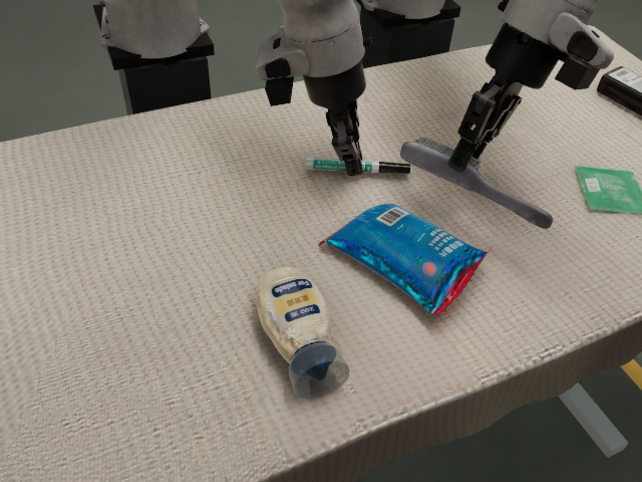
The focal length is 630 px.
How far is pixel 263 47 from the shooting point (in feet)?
2.537

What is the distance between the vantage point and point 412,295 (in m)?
0.719

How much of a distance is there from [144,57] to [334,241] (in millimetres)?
525

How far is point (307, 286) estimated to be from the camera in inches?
27.14

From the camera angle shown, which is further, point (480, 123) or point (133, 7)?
point (133, 7)

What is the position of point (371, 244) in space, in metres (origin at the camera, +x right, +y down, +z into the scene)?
(0.060, 0.004, 0.749)

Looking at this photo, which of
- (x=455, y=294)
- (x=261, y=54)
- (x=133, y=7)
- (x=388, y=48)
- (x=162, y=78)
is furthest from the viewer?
(x=388, y=48)

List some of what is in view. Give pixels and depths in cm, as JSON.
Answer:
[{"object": "cream mayonnaise bottle", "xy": [288, 306], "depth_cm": 66.7}, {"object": "grey brush", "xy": [417, 156], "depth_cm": 80.4}, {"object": "green flat packet", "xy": [622, 191], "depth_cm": 88.5}, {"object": "blue bag", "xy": [405, 264], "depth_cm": 72.9}, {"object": "brown bottle", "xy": [616, 87], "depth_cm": 104.0}]

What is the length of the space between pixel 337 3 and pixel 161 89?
20.20 inches

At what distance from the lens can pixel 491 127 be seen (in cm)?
73.8

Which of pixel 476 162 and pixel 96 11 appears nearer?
pixel 476 162

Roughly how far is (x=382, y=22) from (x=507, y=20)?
0.544 m

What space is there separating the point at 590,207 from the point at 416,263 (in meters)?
0.298

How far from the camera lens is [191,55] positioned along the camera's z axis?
109.7 centimetres

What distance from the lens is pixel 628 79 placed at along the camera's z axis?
1.039 m

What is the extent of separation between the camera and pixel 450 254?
2.430 feet

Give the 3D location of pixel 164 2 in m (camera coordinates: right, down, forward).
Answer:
(-0.251, -0.381, 1.021)

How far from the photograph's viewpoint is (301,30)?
2.320 feet
